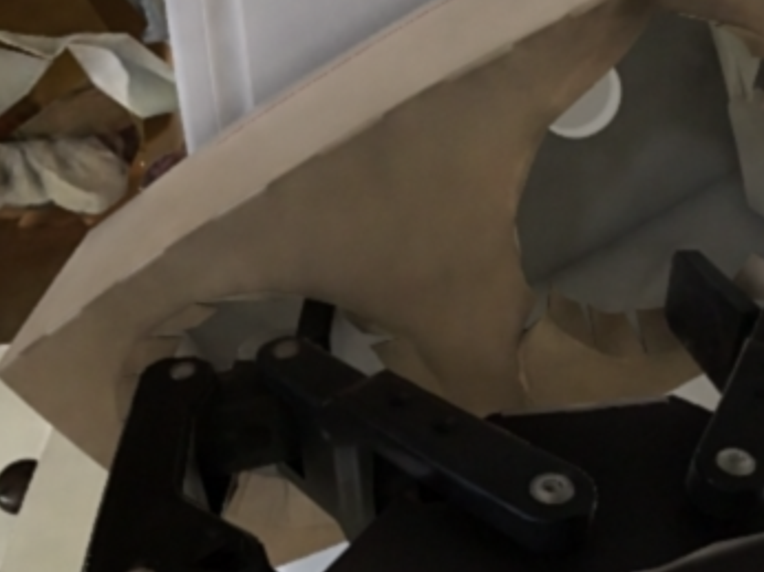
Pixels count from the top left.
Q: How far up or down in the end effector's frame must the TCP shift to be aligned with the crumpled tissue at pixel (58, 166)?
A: 2.3cm down
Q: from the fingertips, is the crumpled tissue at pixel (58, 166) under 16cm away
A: No
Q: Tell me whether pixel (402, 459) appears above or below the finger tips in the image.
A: Below
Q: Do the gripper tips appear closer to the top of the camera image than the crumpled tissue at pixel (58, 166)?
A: No
